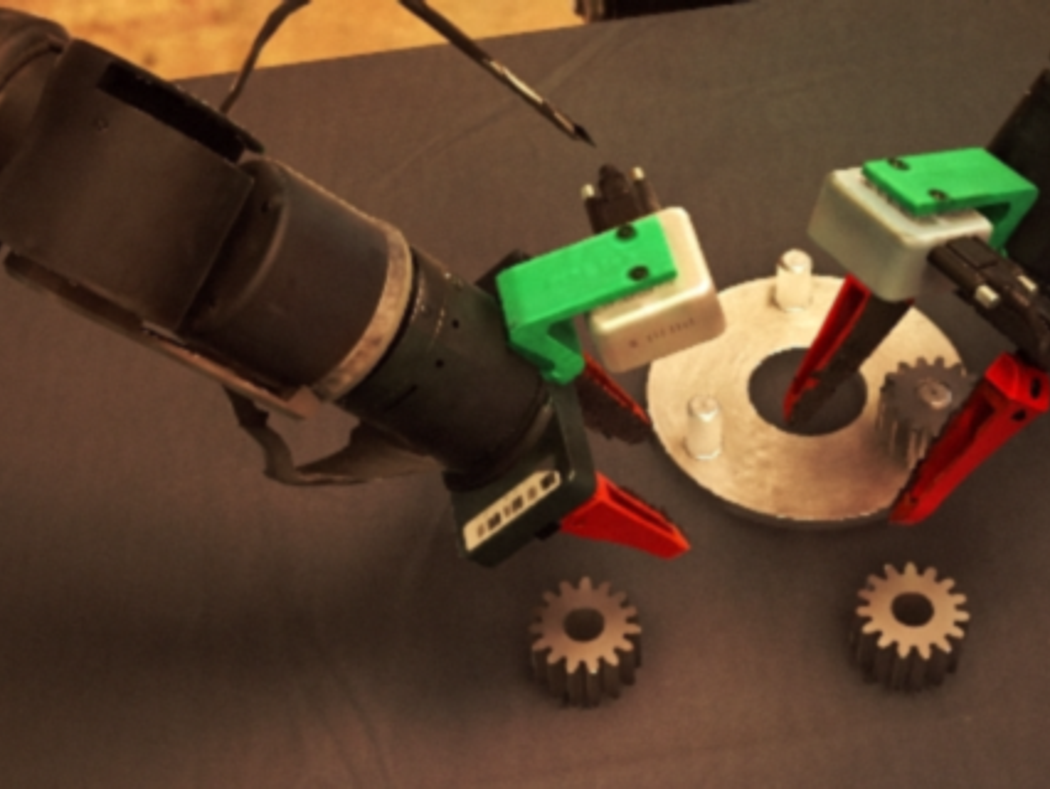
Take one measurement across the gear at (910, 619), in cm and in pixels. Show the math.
Physical size ≈ 4.3 cm
Edge pixels: (894, 690), (920, 577)
Size in the image = sqrt((920 - 894)^2 + (690 - 577)^2) = 116 px
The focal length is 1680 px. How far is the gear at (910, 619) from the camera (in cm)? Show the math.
Depth = focal length * physical size / size in the image = 1680 * 4.3 / 116 = 62.3 cm
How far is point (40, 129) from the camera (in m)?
0.453
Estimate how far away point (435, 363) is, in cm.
51.8
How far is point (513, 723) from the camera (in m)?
0.633
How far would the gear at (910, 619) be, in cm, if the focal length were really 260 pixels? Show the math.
Depth = focal length * physical size / size in the image = 260 * 4.3 / 116 = 9.6 cm
